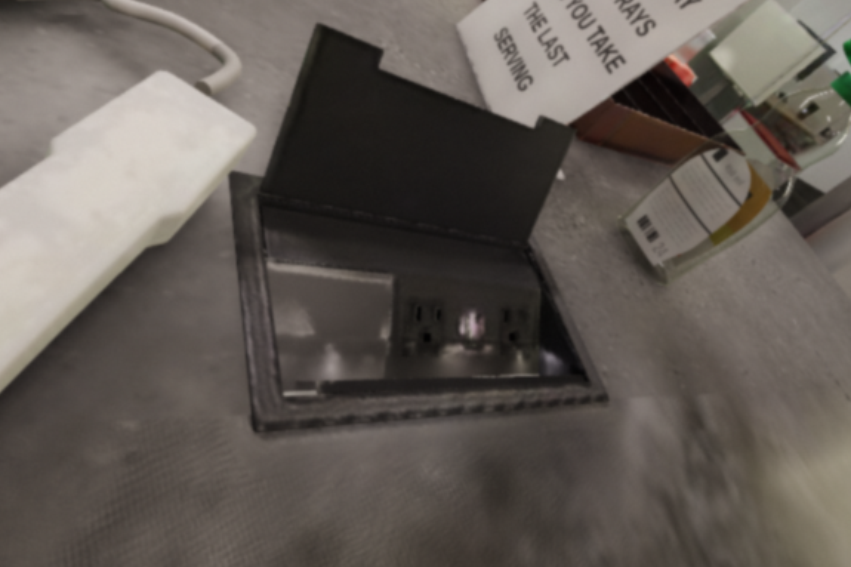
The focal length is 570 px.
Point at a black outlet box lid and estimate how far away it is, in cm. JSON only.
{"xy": [435, 147], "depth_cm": 34.0}
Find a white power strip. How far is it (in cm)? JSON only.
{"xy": [34, 243], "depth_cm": 17.6}
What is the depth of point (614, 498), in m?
0.31
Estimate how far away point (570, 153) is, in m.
0.59
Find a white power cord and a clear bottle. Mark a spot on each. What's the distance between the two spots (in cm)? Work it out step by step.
White power cord: at (176, 22), depth ≈ 29.5 cm
Clear bottle: at (699, 212), depth ≈ 47.7 cm
Gap in the image plane ≈ 35.4 cm
Depth gap = 47.7 - 29.5 = 18.2 cm
Total distance = √(gap in the image plane² + depth gap²) = √(35.4² + 18.2²) = 39.8 cm
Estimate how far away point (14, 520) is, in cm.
15.9
